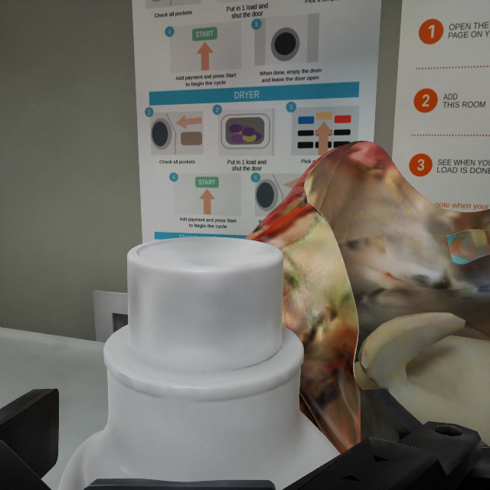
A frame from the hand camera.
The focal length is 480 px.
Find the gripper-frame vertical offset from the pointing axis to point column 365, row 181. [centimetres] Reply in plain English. In the end effector's frame, the vertical correction needed to align with point column 365, row 181 is 12 centimetres up.
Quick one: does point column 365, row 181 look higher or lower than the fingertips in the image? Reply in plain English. In the image, point column 365, row 181 appears higher than the fingertips.
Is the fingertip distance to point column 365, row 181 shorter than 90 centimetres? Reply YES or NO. YES
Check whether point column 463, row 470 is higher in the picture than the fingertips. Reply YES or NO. NO.
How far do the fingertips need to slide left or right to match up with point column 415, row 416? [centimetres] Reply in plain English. The sideways correction needed to align the end effector with point column 415, row 416 is 14 centimetres to the right.
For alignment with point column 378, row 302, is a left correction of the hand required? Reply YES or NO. NO
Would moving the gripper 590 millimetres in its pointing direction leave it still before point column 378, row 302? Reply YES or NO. NO
